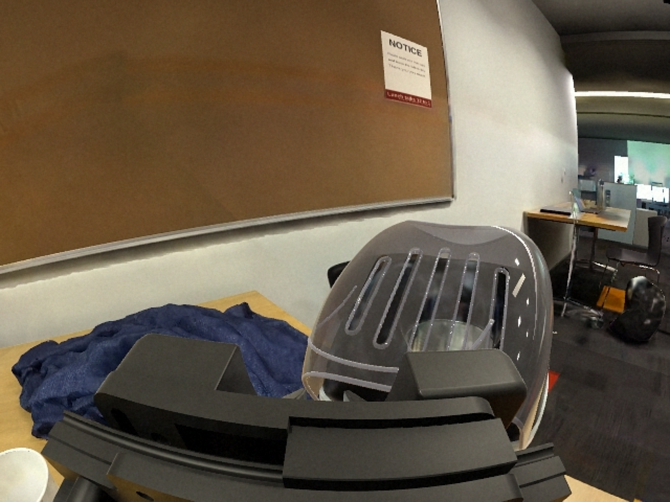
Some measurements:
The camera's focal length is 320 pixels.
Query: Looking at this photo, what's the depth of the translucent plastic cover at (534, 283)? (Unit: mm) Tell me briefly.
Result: That's 114 mm.
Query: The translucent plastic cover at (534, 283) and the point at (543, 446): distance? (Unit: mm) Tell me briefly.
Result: ~96 mm
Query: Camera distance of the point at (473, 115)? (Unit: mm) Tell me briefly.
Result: About 1408 mm from the camera.
